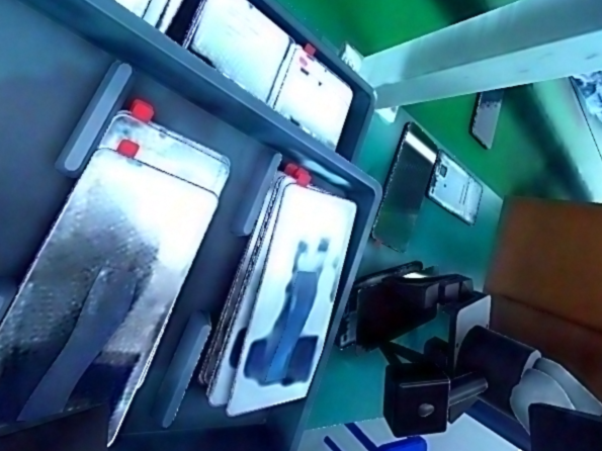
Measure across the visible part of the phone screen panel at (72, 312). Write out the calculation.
Physical size: about 8.0 cm
Edges: (20, 284), (151, 355)
Size in pixels = sqrt((151 - 20)^2 + (355 - 284)^2) = 149 px
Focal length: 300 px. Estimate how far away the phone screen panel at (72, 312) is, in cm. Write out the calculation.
Distance from the camera = focal length * physical size / size in pixels = 300 * 8.0 / 149 = 16.1 cm
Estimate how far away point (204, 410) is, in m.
0.217
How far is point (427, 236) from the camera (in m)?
0.450
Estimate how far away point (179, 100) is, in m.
0.193
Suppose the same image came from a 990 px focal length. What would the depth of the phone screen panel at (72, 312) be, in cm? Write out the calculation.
Distance from the camera = focal length * physical size / size in pixels = 990 * 8.0 / 149 = 53.2 cm
